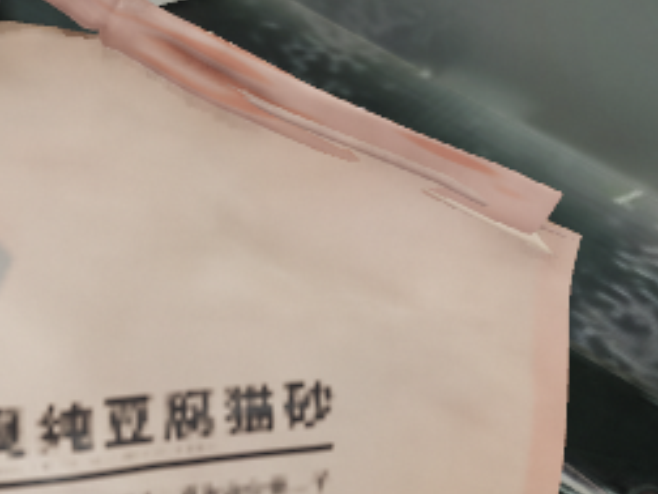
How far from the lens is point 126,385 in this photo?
0.32 m

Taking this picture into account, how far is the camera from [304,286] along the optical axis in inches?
12.87

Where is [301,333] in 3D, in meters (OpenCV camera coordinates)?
(-0.006, 0.018, 0.326)

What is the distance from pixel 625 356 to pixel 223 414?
34.4cm

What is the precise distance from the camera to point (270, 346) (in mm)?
324

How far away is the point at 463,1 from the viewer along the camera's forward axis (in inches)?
31.67

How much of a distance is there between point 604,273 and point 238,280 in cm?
37.4

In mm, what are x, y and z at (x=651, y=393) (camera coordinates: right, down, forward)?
(131, 60, 621)

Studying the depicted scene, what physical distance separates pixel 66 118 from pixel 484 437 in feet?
0.39

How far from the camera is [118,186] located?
1.010ft

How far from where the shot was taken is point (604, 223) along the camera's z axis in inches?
27.25

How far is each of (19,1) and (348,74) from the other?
0.16m

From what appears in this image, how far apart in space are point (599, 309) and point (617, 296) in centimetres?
1.3

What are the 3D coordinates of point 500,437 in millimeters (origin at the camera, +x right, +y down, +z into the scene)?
(38, 43, 344)

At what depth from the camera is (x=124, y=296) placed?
1.027 feet

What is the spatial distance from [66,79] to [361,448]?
10.1cm

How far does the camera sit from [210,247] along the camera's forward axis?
1.052ft

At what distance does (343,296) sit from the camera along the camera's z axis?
1.080 ft
